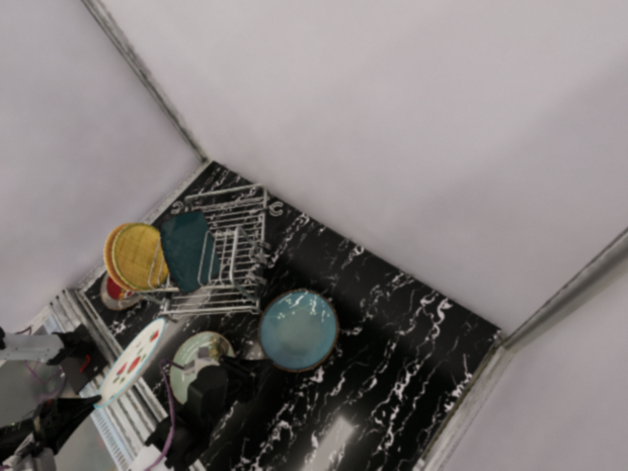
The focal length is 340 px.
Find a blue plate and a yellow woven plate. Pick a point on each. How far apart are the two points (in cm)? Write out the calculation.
Blue plate: pixel (289, 334), depth ≈ 89.7 cm
Yellow woven plate: pixel (141, 249), depth ≈ 89.8 cm
Difference across the image ≈ 45.4 cm
Depth difference = 89.8 − 89.7 = 0.1 cm
Straight-line distance = √(difference across the image² + depth difference²) = √(45.4² + 0.1²) = 45.4 cm
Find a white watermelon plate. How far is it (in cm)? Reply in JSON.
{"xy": [126, 365], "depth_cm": 75.9}
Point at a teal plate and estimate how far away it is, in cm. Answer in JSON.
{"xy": [184, 228], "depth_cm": 84.4}
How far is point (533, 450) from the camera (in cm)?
31.9
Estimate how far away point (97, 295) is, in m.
1.215
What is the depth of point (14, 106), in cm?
92.5
